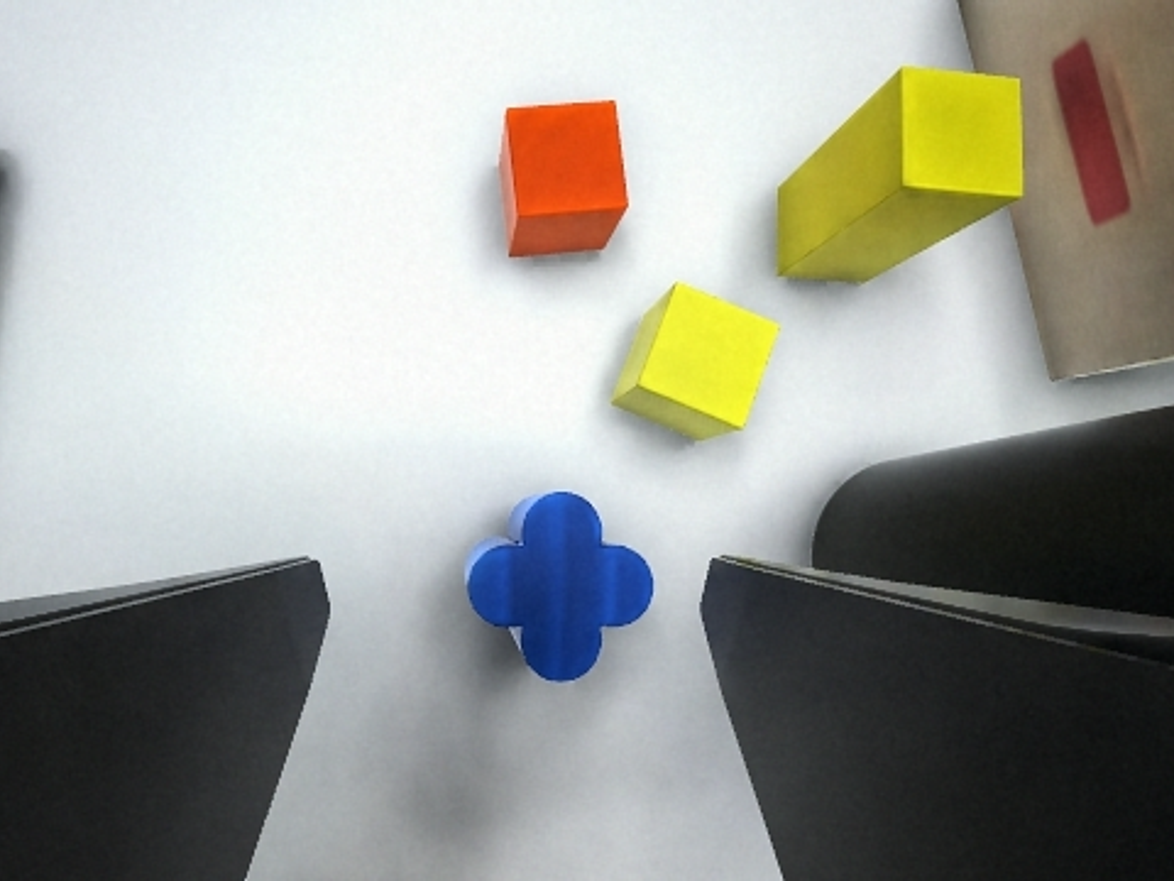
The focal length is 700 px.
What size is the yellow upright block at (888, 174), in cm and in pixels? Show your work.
Real span ≈ 6.0 cm
Edge pixels: (790, 174), (1021, 174)
Span in pixels = 1021 - 790 = 231 px
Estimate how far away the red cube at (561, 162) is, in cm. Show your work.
Real span ≈ 3.9 cm
Edge pixels: (556, 105), (569, 251)
Span in pixels = √((569 - 556)² + (251 - 105)²) = 147 px
Depth = focal length · real span / span in pixels = 700 · 3.9 / 147 = 18.6 cm
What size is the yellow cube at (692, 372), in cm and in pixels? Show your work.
Real span ≈ 3.9 cm
Edge pixels: (671, 428), (721, 301)
Span in pixels = √((721 - 671)² + (428 - 301)²) = 136 px
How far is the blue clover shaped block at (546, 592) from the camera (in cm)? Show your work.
Real span ≈ 2.9 cm
Edge pixels: (511, 628), (601, 538)
Span in pixels = √((601 - 511)² + (628 - 538)²) = 127 px
Depth = focal length · real span / span in pixels = 700 · 2.9 / 127 = 16.0 cm
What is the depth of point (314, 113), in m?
0.20
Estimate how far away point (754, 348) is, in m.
0.18
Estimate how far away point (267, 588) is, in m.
0.08
